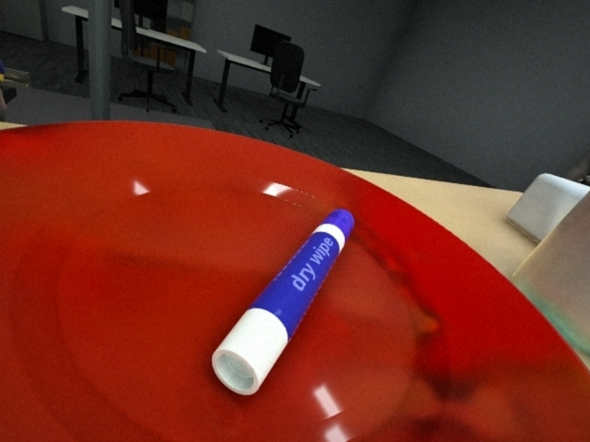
Q1. Compute the depth of the blue marker near (x=274, y=307) in camera coordinates. Give it in centimeters. Digits only.
A1. 9.0

Q2. Which is farther from the spot the photo was taken from, pixel (x=167, y=361) or pixel (x=176, y=295)?
A2. pixel (x=176, y=295)

Q3. How far does the camera sit from pixel (x=554, y=361)? Give it in centimeters. Digits only.
A3. 11.6

Q4. I'm trying to tell which is farther from the camera, pixel (x=47, y=347) or pixel (x=430, y=358).
A4. pixel (x=430, y=358)

Q5. Next, the distance between pixel (x=554, y=361) and the blue marker near (x=274, y=307). Give it in centimeters. Digits only.
A5. 11.1

Q6. Could you estimate how far pixel (x=498, y=305) is from the camera? Give it in centimeters. Digits only.
A6. 14.2

